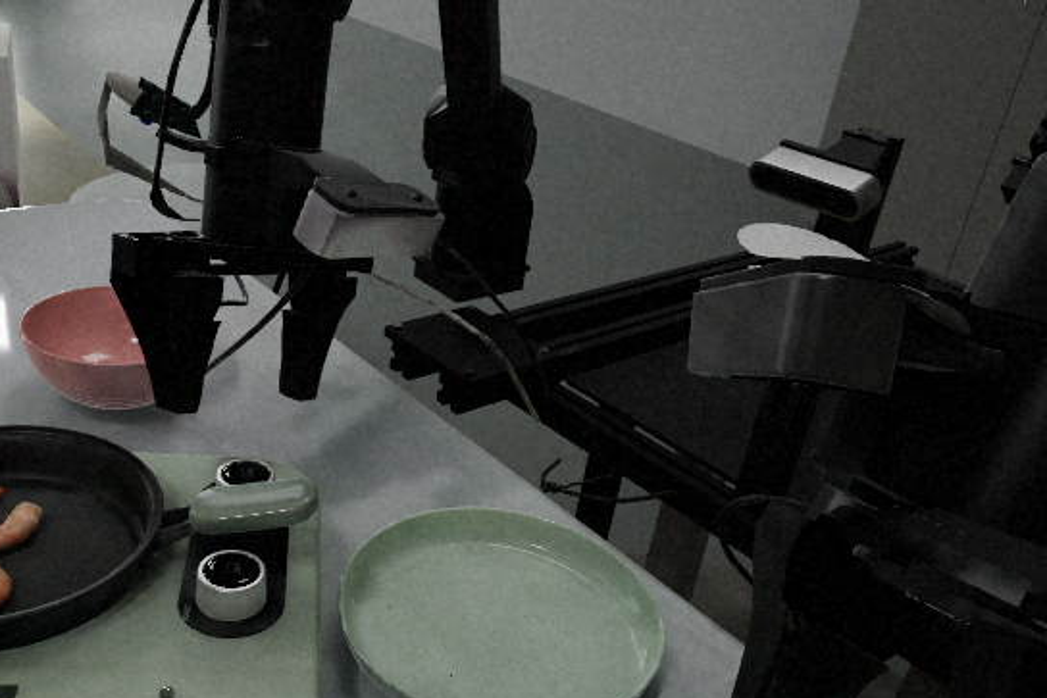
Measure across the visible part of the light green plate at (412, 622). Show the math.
Real span ~ 18.0 cm
Edge pixels: (341, 624), (661, 624)
Span in pixels = 661 - 341 = 320 px
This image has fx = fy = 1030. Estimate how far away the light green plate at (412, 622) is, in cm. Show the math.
Distance from the camera = focal length * real span / span in pixels = 1030 * 18.0 / 320 = 57.9 cm
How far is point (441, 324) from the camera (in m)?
1.00
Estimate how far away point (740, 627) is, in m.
1.11
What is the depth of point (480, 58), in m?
0.85
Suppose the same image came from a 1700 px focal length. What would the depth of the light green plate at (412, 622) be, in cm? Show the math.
Distance from the camera = focal length * real span / span in pixels = 1700 * 18.0 / 320 = 95.6 cm
